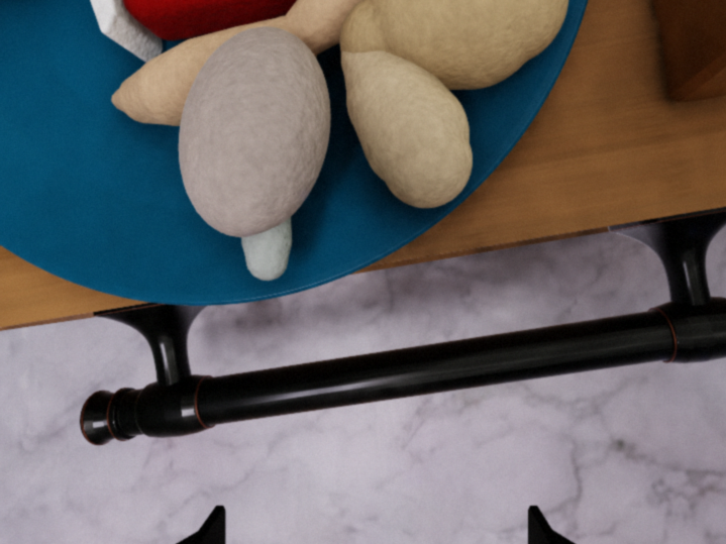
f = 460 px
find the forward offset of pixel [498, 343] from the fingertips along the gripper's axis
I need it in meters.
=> 0.049m
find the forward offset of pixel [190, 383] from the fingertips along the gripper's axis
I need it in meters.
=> 0.060m
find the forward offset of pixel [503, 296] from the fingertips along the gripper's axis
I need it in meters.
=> 0.142m
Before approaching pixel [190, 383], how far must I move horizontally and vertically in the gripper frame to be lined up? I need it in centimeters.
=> 8.5cm left, 2.7cm up
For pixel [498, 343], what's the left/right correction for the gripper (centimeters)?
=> 5.0cm right
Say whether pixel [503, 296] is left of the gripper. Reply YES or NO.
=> NO
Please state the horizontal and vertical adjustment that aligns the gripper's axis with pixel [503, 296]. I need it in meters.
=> 0.075m right, 0.060m up
